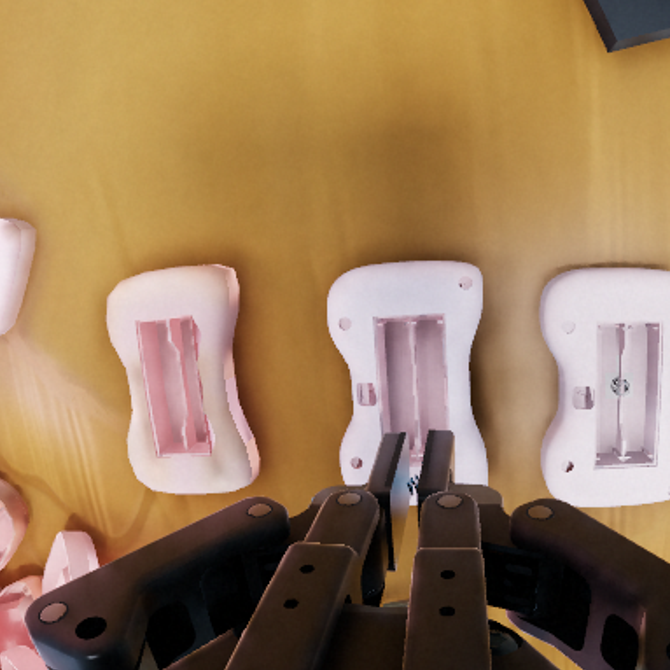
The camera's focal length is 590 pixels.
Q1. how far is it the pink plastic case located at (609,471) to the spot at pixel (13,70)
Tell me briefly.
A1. approx 30.1 cm

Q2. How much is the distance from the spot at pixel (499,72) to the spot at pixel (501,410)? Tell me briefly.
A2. Roughly 12.2 cm.

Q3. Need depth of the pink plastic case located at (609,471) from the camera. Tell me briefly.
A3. 18.1 cm from the camera.

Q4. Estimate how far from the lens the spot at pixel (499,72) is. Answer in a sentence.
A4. I'd estimate 18.8 cm.

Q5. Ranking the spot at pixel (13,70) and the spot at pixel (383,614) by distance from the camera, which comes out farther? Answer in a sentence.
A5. The spot at pixel (13,70) is further.

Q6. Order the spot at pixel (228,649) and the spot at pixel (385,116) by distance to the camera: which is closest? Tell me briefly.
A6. Looks like the spot at pixel (228,649).

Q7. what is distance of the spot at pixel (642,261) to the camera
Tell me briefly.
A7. 18.6 cm from the camera.

